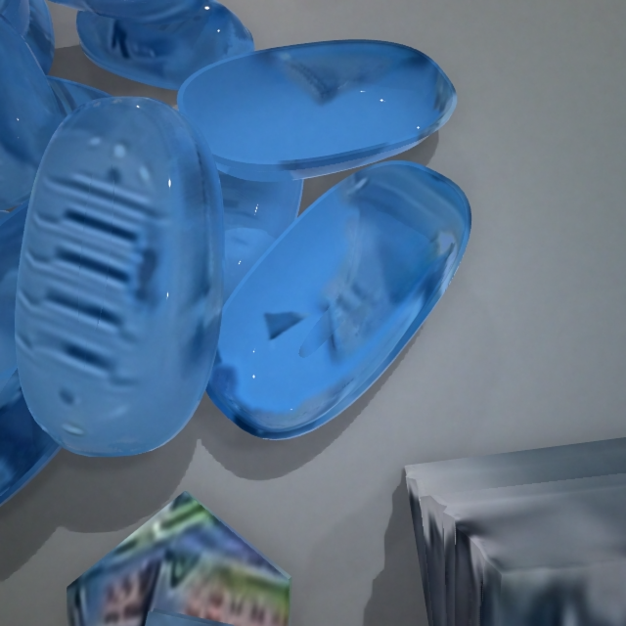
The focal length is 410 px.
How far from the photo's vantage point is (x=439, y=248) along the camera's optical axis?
0.519ft

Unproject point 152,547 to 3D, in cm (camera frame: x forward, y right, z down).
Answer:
(13.3, -5.2, 7.5)

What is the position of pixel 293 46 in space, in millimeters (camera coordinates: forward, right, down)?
(169, -8, -109)

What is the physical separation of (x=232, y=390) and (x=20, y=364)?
6.2 cm

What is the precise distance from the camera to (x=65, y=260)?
11.1 centimetres

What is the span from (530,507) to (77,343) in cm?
11.5

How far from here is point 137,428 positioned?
0.107 m

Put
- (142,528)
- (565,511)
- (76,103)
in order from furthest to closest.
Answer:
(76,103), (142,528), (565,511)

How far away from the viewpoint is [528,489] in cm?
10.4

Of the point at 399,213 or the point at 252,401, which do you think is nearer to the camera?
the point at 252,401

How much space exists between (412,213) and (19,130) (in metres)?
0.161

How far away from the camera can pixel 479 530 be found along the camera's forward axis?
3.38 inches

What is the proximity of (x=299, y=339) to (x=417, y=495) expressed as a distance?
0.216 feet

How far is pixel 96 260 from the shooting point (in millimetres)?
111

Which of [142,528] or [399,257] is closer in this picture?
[142,528]

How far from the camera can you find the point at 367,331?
153 millimetres

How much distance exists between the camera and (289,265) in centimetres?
16.0
